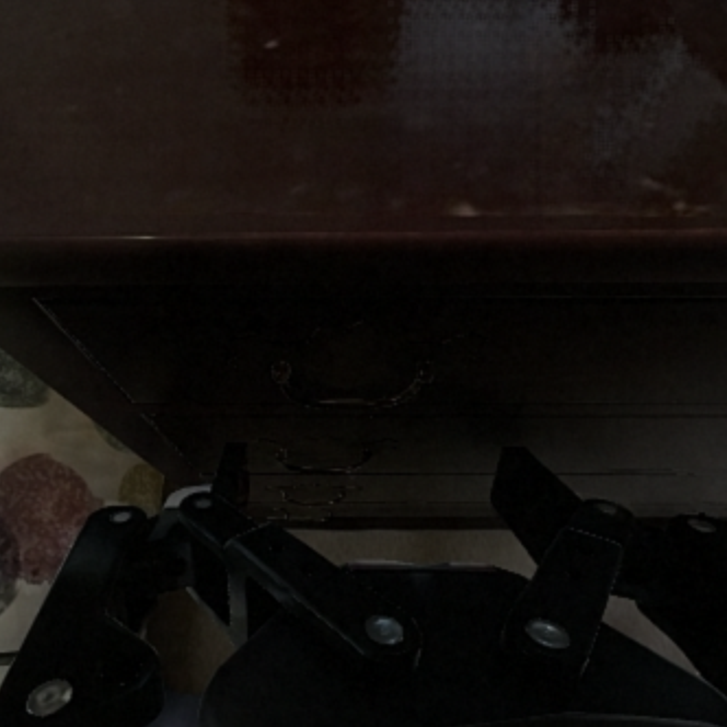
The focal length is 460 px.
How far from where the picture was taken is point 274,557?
0.081m

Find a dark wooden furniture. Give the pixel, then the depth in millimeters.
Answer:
[305,364], 205 millimeters

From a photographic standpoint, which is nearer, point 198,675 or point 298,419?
point 298,419

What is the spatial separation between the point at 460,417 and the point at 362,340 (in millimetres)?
118

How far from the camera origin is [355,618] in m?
0.069

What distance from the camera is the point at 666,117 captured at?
0.488ft

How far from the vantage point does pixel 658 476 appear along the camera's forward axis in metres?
0.469

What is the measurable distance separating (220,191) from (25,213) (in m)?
0.048

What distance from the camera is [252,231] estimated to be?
4.59 inches

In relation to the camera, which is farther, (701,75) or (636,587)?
(701,75)

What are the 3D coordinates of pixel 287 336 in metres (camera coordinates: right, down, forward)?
(-0.034, -0.008, 0.184)

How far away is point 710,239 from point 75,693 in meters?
0.162

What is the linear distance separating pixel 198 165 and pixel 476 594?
0.119 meters

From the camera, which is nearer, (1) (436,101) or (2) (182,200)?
(2) (182,200)

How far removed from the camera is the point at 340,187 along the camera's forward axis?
0.126 metres

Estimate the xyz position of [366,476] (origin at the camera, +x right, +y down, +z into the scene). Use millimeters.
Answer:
(-5, 111, 425)

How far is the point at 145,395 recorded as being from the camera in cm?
22.5

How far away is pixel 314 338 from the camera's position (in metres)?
0.185
